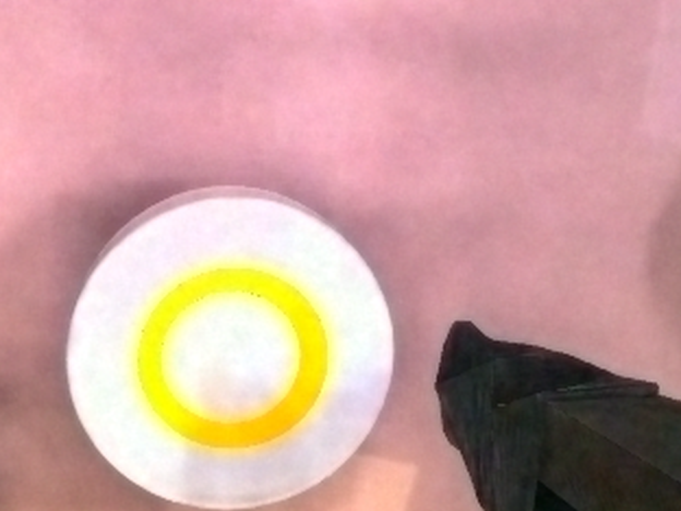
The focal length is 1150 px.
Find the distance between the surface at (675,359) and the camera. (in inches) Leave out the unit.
6.9
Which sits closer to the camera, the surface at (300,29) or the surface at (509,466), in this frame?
surface at (509,466)
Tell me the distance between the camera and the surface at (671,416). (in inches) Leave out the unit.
4.5
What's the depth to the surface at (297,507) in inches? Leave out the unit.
6.7
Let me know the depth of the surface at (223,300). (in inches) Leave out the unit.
5.3
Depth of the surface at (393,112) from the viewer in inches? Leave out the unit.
6.2
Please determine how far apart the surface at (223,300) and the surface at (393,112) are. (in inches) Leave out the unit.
1.6
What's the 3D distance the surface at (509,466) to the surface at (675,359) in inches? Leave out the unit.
2.2
